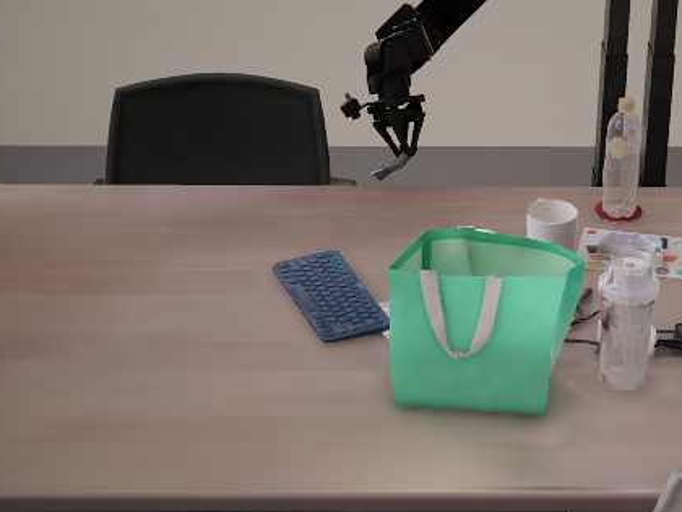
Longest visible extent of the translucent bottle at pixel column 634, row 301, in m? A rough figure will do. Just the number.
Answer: 0.2
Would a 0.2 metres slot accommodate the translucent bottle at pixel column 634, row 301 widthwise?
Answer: Yes.
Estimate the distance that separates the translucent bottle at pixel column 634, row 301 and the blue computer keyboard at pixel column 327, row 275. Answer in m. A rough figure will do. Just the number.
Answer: 0.6
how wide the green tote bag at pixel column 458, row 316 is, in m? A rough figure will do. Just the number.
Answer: 0.3
